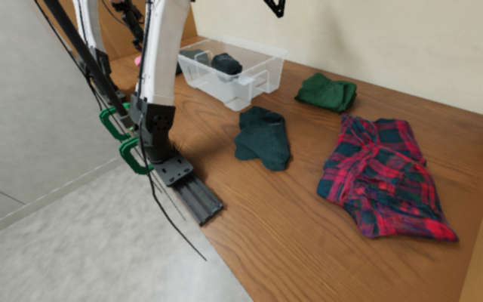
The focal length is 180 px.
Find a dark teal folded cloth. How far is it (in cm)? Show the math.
Position in the image: (272, 137)
Opposite edges: (240, 130), (289, 146)
Apparent size = sqrt((289 - 240)**2 + (146 - 130)**2) = 52 px
True size ~ 13.8 cm
Depth = focal length * true size / apparent size = 180 * 13.8 / 52 = 47.8 cm
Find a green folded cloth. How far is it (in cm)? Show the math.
Position in the image: (318, 86)
Opposite edges: (301, 85), (353, 100)
Apparent size = sqrt((353 - 301)**2 + (100 - 85)**2) = 54 px
True size ~ 17.3 cm
Depth = focal length * true size / apparent size = 180 * 17.3 / 54 = 57.7 cm
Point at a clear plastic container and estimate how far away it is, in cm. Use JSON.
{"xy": [259, 58], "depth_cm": 73.3}
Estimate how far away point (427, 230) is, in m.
0.29
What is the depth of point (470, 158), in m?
0.43
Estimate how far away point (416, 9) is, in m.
0.52
